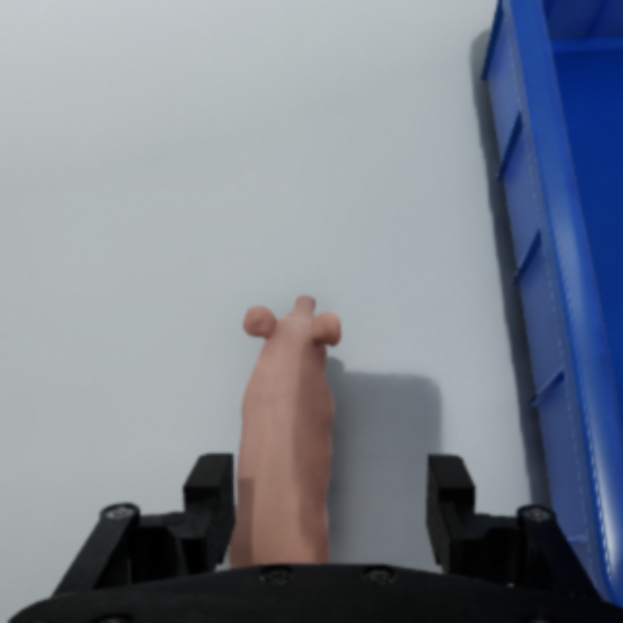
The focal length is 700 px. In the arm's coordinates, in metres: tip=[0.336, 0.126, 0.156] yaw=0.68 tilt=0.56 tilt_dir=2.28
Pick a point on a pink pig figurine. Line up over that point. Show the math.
Pink pig figurine: at (298, 476)
Spot straight below the gripper: (335, 523)
Gap right in the image ≈ -0.010 m
Gap up in the image ≈ 0.010 m
Image right, in the arm's axes = (cos(yaw), sin(yaw)) = (cos(0.68), sin(0.68)) = (0.778, 0.629)
Image up, in the arm's axes = (-sin(yaw), cos(yaw)) = (-0.629, 0.778)
Move = gap right · image right + gap up · image up = -0.010 · (0.778, 0.629) + 0.010 · (-0.629, 0.778) = (-0.014, 0.001) m
Target = tip + move = (0.336, 0.126) + (-0.014, 0.001) = (0.322, 0.127) m
Length of the move = √((-0.014)² + 0.001²) = 0.014 m
Lined up to begin with (within 0.02 m)? 0.014 < 0.02, so yes
